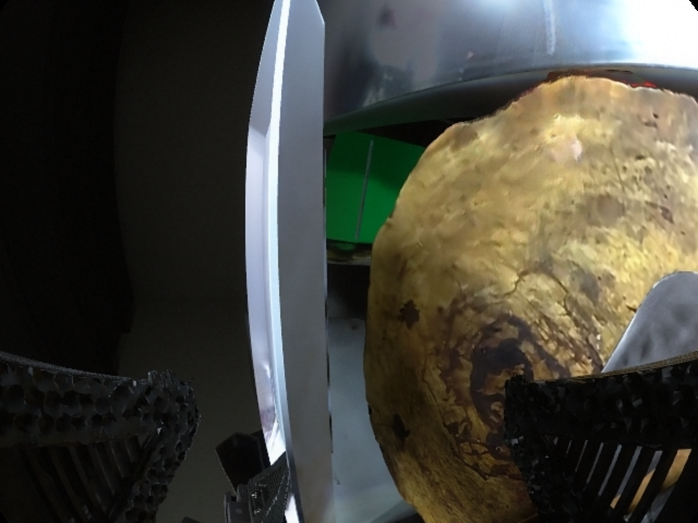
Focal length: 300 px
Prompt: Please tell me whether the metal tray at x=286, y=137 or the point at x=386, y=62 is farther from the camera. Format: JSON
Response: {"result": "point at x=386, y=62"}

Prompt: Please tell me whether the point at x=279, y=337 or the point at x=445, y=211 is farther from the camera. Format: JSON
Response: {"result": "point at x=445, y=211"}

Prompt: Please tell me whether the point at x=615, y=361 or the point at x=555, y=36 is farther from the camera. Format: JSON
Response: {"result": "point at x=555, y=36"}

Prompt: How far into the scene is the point at x=497, y=0, counting from the camera (m)? Format: JSON
Response: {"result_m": 0.232}

Prompt: Where along the depth axis is the point at x=513, y=349, counting from the camera (m)? Format: JSON
Response: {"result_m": 0.257}

